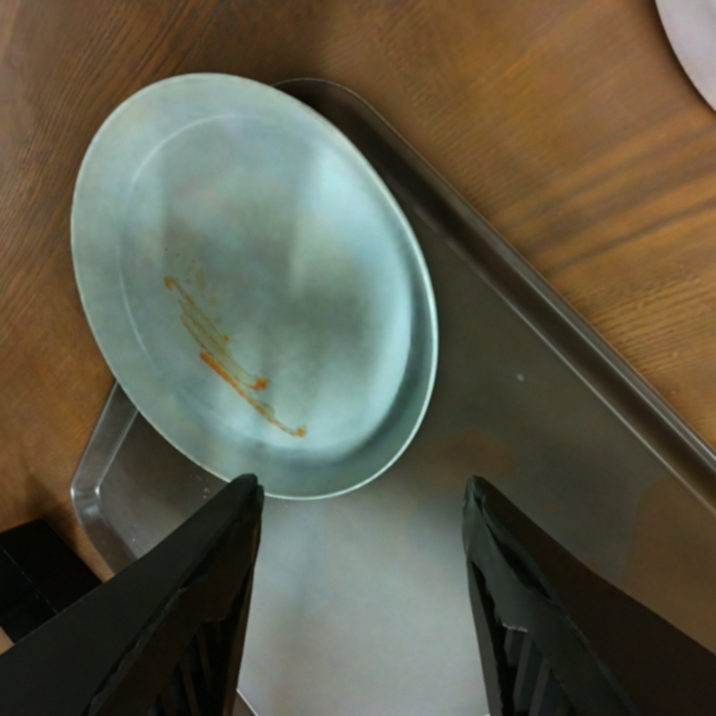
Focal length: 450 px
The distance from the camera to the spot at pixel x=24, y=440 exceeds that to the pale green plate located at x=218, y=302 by 212mm.
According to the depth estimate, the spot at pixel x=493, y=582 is 74mm from the camera.
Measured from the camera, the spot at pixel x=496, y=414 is 179mm away.
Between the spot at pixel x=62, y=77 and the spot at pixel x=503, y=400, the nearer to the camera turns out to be the spot at pixel x=503, y=400.
